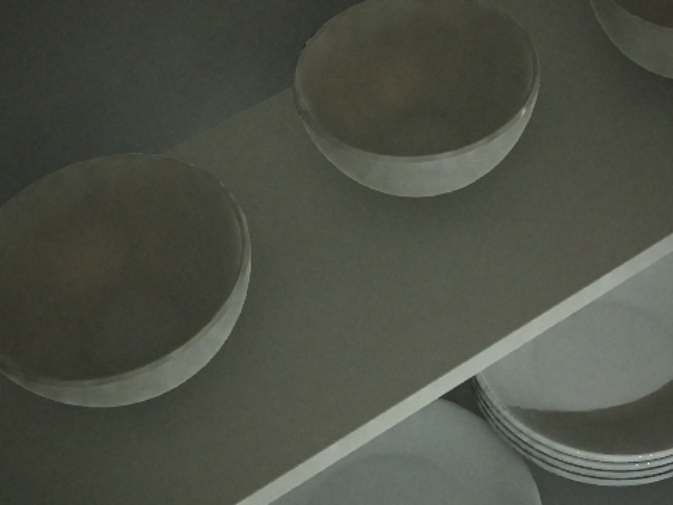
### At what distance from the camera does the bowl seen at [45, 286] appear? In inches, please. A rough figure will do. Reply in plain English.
The z-distance from the camera to the bowl seen at [45, 286] is 23 inches.

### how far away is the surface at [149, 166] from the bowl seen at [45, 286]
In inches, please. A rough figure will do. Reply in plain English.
The estimated distance from the surface at [149, 166] to the bowl seen at [45, 286] is 3 inches.

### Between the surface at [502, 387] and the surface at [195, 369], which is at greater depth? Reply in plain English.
Between the surface at [502, 387] and the surface at [195, 369], the one lying at greater depth is the surface at [502, 387].

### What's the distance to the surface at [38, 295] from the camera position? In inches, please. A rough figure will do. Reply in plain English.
The surface at [38, 295] appears at a camera distance of 23 inches.

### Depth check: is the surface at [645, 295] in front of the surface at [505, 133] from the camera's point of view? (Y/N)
N

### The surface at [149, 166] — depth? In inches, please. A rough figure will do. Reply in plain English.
The range from the camera to the surface at [149, 166] is 23 inches.

